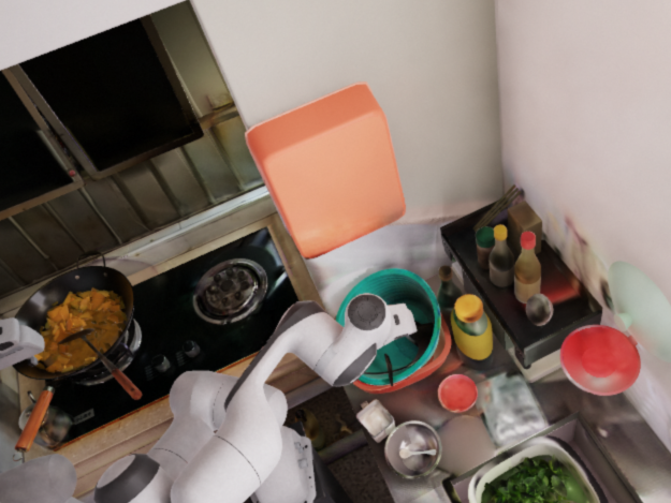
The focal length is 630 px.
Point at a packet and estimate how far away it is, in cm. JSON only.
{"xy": [502, 426], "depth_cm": 146.9}
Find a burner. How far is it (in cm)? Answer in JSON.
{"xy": [232, 287], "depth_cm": 188.7}
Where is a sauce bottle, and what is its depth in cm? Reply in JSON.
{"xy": [502, 260], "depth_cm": 142.3}
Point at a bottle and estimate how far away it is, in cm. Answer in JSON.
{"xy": [527, 279], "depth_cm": 139.1}
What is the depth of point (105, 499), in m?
0.940
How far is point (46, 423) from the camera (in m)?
1.618
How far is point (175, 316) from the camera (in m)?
1.887
